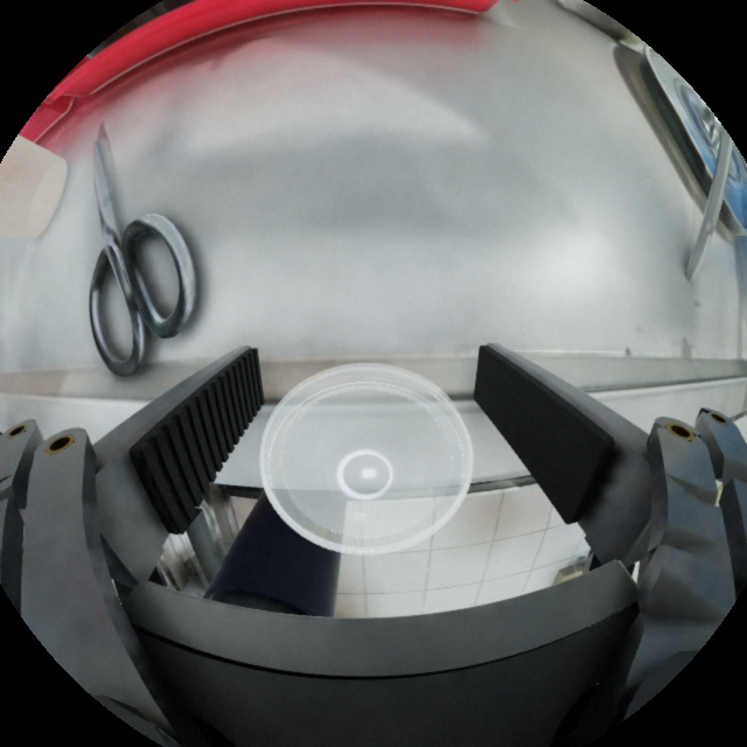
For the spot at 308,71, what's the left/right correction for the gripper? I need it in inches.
1.3 inches to the left, more or less.
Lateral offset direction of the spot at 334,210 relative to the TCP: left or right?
Should be left.
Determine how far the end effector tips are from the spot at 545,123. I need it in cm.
approx 17.1 centimeters
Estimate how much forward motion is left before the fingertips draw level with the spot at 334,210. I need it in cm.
Roughly 2.6 centimeters ahead of the tips.
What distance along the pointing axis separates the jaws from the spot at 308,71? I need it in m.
I'd say 0.043 meters.
